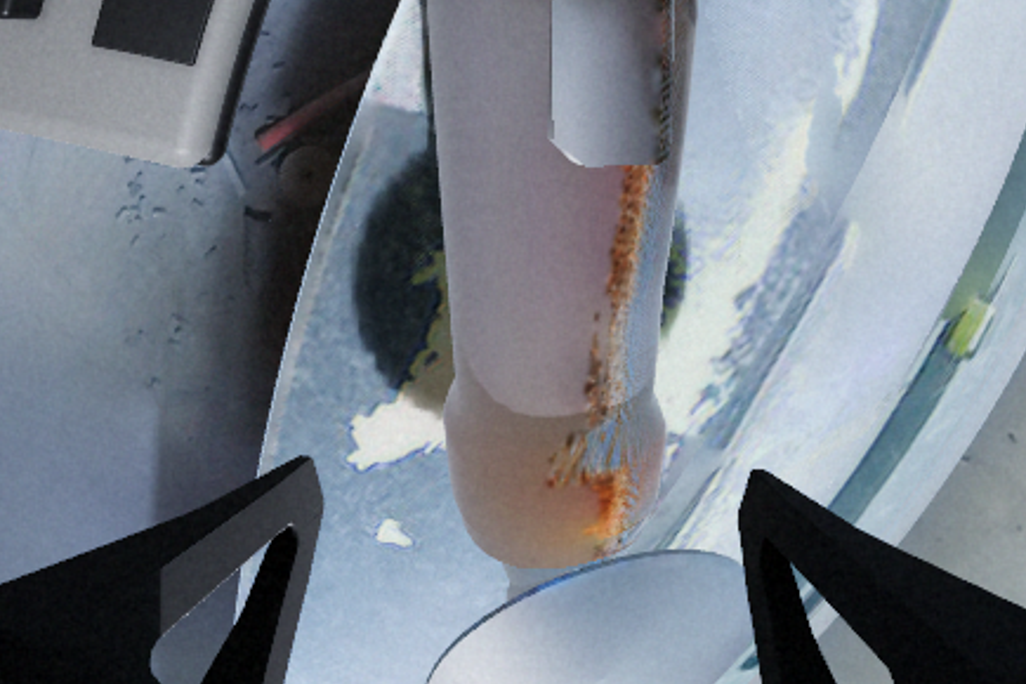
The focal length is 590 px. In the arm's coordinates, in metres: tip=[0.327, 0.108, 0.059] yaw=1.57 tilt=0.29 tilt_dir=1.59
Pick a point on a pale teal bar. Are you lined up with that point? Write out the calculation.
Pale teal bar: at (942, 359)
Spot straight below the gripper: (485, 379)
Offset right in the picture ≈ 0.263 m
Offset up in the picture ≈ -0.054 m (measured parallel to the ground, though from here the point appears above the landing spot)
Picture right, in the arm's axes = (cos(yaw), sin(yaw)) = (cos(1.57), sin(1.57)) = (0.001, 1.000)
Picture up, in the arm's axes = (-sin(yaw), cos(yaw)) = (-1.000, 0.001)
Move = offset right × picture right + offset up × picture up = 0.263 × (0.001, 1.000) + (-0.054) × (-1.000, 0.001) = (0.054, 0.263) m
Target = tip + move = (0.327, 0.108) + (0.054, 0.263) = (0.381, 0.371) m
Distance to move = √(0.054² + 0.263²) = 0.268 m
Lined up (within 0.02 m)? 0.268 ≥ 0.02, so no
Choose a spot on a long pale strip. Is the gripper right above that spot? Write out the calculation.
Long pale strip: at (864, 340)
Spot straight below the gripper: (485, 379)
Offset right in the picture ≈ 0.205 m
Offset up in the picture ≈ -0.042 m (measured parallel to the ground, though from here the point appears above the landing spot)
Picture right, in the arm's axes = (cos(yaw), sin(yaw)) = (cos(1.57), sin(1.57)) = (0.001, 1.000)
Picture up, in the arm's axes = (-sin(yaw), cos(yaw)) = (-1.000, 0.001)
Move = offset right × picture right + offset up × picture up = 0.205 × (0.001, 1.000) + (-0.042) × (-1.000, 0.001) = (0.042, 0.205) m
Target = tip + move = (0.327, 0.108) + (0.042, 0.205) = (0.369, 0.313) m
Distance to move = √(0.042² + 0.205²) = 0.209 m
Lined up (within 0.02 m)? 0.209 ≥ 0.02, so no
